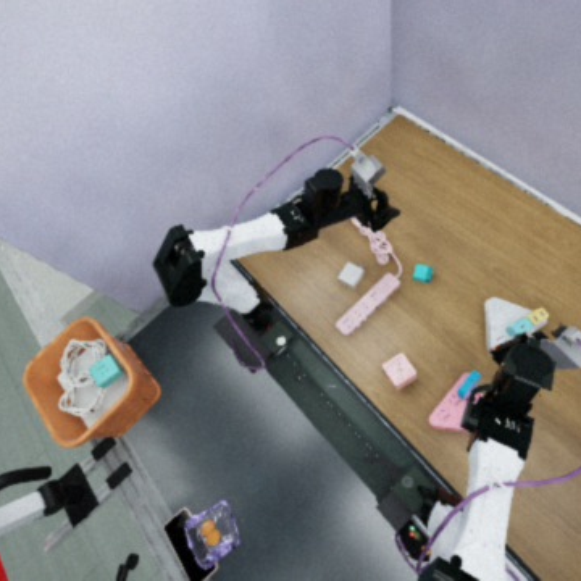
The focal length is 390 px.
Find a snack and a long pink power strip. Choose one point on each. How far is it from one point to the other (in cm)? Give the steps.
Snack: pixel (202, 528), depth: about 89.6 cm
Long pink power strip: pixel (389, 280), depth: about 103.9 cm
Difference across the image: about 73.2 cm
Depth difference = 103.9 - 89.6 = 14.3 cm
Distance = sqrt(difference across the image^2 + depth difference^2) = sqrt(73.2^2 + 14.3^2) = 74.6 cm
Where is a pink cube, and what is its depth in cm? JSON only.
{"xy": [407, 372], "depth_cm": 90.9}
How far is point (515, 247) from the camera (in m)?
1.028
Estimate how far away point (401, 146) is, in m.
1.223
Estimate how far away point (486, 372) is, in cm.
93.1
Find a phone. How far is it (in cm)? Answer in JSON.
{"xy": [188, 560], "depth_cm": 89.7}
